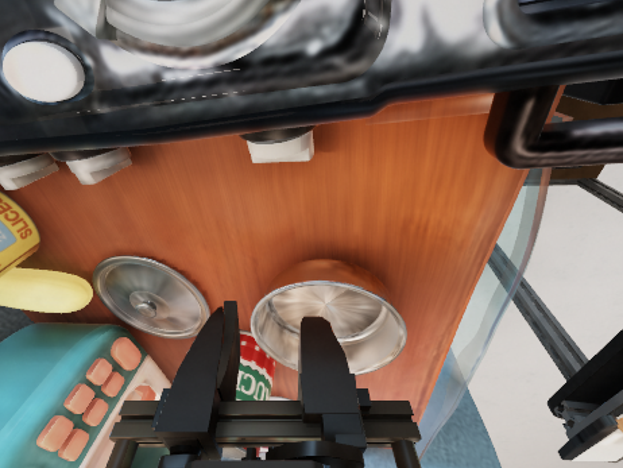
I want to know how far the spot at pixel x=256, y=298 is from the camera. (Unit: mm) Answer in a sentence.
It's 203 millimetres away.
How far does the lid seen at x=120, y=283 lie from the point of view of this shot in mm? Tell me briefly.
Estimated at 198 millimetres.
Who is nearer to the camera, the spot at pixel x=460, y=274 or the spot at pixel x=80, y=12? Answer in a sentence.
The spot at pixel x=80, y=12 is in front.
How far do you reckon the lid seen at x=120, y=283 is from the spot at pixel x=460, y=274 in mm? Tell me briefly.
Somewhere around 243 millimetres.
